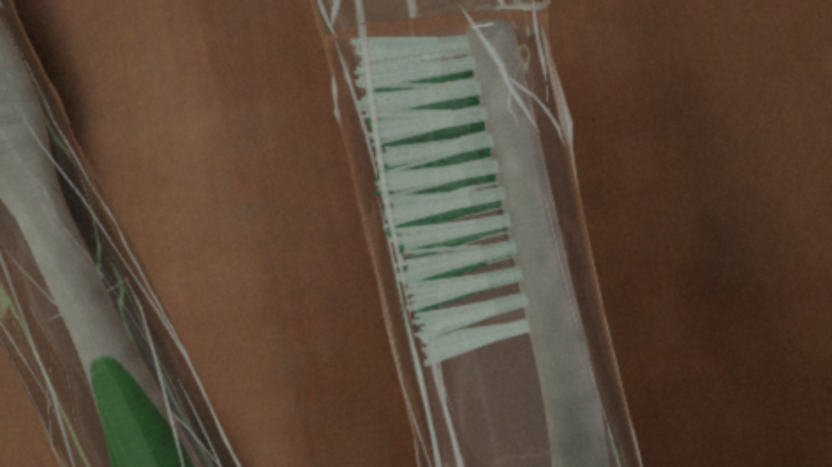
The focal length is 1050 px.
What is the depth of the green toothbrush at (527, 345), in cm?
9.3
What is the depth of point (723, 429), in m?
0.140
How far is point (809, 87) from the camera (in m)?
0.135
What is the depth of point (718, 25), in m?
0.134
